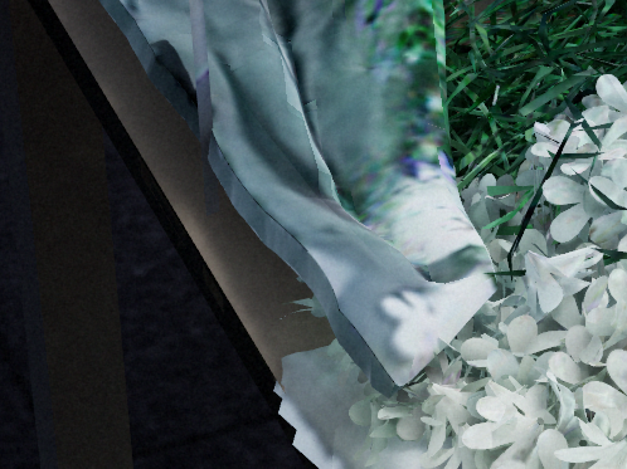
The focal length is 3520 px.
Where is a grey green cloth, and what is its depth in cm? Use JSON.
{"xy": [312, 89], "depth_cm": 118.2}
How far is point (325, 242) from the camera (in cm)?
106.8
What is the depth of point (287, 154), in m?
1.137
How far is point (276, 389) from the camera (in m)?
1.102
